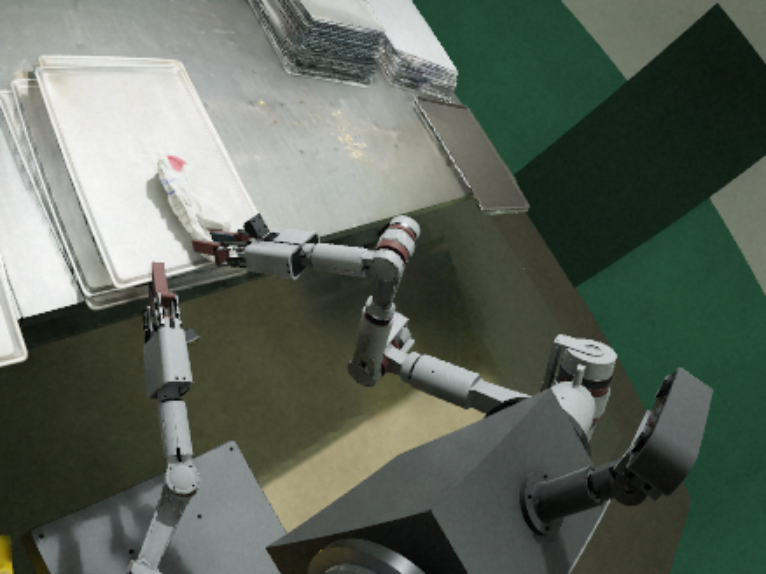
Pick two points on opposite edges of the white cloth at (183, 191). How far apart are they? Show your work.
Actual size ≈ 15.4 cm
Endpoints: (157, 158), (213, 229)
Size in the image = √((213 − 157)² + (229 − 158)²) = 90 px
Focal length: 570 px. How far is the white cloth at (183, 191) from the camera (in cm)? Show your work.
Distance from the camera = focal length × actual size / size in the image = 570 × 15.4 / 90 = 97.5 cm
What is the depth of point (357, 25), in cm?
157.5
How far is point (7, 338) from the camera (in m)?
0.700
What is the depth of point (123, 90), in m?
1.029
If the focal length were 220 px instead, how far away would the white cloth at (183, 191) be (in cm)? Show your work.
Distance from the camera = focal length × actual size / size in the image = 220 × 15.4 / 90 = 37.6 cm
